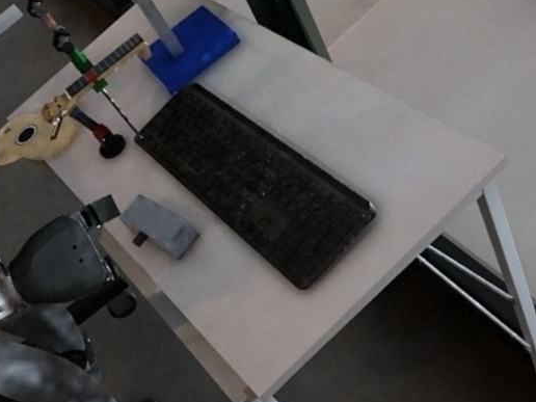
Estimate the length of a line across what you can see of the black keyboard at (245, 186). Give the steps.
True span ≈ 13.1 cm
Edge pixels: (218, 217), (284, 143)
Span in pixels = √((284 - 218)² + (217 - 143)²) = 99 px
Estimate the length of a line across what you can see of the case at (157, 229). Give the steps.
True span ≈ 5.3 cm
Edge pixels: (150, 243), (169, 208)
Span in pixels = √((169 - 150)² + (243 - 208)²) = 40 px
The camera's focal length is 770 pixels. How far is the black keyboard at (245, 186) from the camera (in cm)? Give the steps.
Distance from the camera = focal length × true span / span in pixels = 770 × 13.1 / 99 = 101.9 cm
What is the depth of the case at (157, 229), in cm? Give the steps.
Distance from the camera = focal length × true span / span in pixels = 770 × 5.3 / 40 = 102.0 cm
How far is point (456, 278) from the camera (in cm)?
148.2
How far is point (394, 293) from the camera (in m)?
1.682
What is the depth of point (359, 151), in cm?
97.8
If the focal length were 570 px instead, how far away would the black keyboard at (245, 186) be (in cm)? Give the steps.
Distance from the camera = focal length × true span / span in pixels = 570 × 13.1 / 99 = 75.4 cm
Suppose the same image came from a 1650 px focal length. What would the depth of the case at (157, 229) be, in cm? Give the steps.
Distance from the camera = focal length × true span / span in pixels = 1650 × 5.3 / 40 = 218.6 cm
